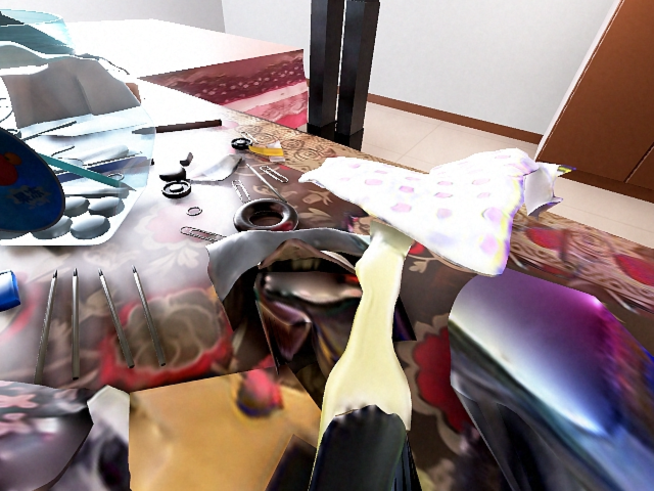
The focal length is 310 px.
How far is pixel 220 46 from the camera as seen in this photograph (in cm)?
174.5

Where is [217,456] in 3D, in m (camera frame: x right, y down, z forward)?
(-0.049, 0.094, 0.138)

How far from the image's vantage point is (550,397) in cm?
13.8

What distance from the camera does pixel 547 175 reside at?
0.734ft

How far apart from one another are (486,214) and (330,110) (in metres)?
0.81

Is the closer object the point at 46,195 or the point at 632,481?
the point at 632,481

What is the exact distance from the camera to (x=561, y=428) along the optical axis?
128mm

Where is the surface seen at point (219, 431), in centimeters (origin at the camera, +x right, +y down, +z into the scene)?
(-5.1, 8.7, 14.6)

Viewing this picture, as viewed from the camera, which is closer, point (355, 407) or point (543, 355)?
point (355, 407)

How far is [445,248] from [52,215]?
25.9cm

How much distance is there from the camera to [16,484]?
0.361ft

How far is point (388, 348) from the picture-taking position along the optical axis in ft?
0.46

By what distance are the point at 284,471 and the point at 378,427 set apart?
0.154 ft

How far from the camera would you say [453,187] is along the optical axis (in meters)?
0.21

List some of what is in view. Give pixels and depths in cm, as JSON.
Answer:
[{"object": "cream brush", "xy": [367, 444], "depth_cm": 11.2}, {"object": "thin grey rod", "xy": [74, 331], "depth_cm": 18.1}, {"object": "dark brown pen", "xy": [193, 124], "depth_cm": 42.0}, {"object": "white polka dot cloth", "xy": [478, 230], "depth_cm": 15.2}, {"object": "black ring", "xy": [288, 211], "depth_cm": 27.7}]

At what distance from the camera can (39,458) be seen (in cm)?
12.2

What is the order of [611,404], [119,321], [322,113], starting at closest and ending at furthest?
1. [611,404]
2. [119,321]
3. [322,113]

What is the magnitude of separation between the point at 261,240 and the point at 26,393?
5.42 inches
